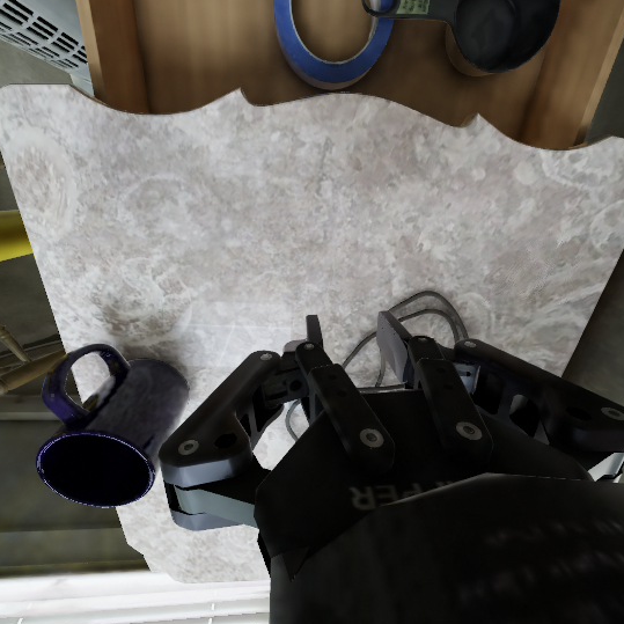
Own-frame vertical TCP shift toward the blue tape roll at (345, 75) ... up
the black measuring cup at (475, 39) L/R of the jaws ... right
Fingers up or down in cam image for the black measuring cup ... up
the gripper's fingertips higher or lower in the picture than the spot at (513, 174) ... lower
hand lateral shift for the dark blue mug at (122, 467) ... 19.1 cm left
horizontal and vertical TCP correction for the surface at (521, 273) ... 18.9 cm right, 0.2 cm up
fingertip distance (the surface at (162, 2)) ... 34.1 cm
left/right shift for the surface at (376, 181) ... 4.0 cm right
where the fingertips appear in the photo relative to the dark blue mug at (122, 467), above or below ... above
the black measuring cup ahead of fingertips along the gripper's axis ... 20.0 cm
